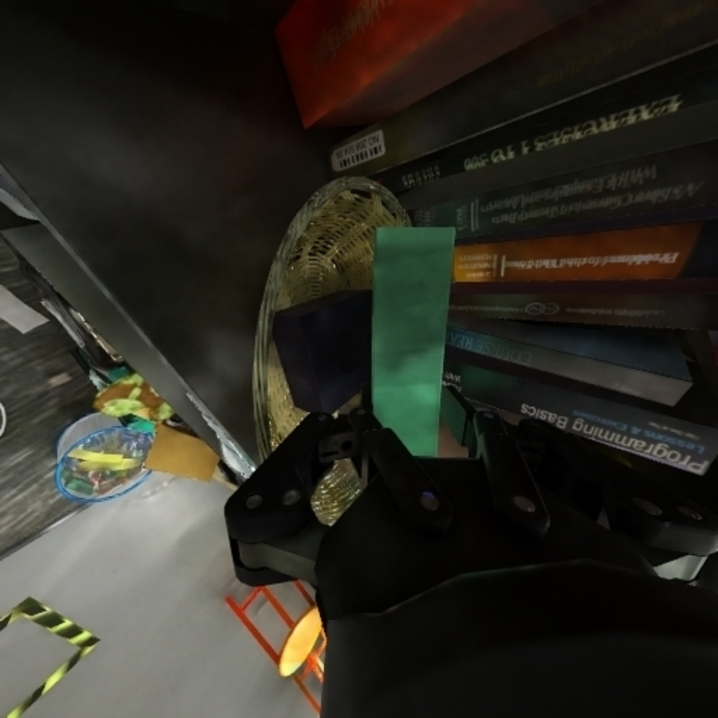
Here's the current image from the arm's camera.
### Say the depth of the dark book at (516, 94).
Around 0.116 meters

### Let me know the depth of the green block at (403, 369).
Around 0.127 meters

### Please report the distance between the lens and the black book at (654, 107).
Around 0.100 meters

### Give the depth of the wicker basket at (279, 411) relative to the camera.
Around 0.184 meters

